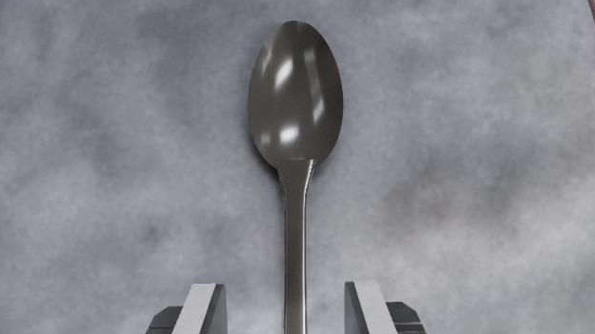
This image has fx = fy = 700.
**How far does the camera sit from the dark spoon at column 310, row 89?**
Estimated at 190mm.

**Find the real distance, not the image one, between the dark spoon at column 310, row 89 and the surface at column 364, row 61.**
Looks like 17mm.

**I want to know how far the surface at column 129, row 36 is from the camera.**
191mm, roughly.

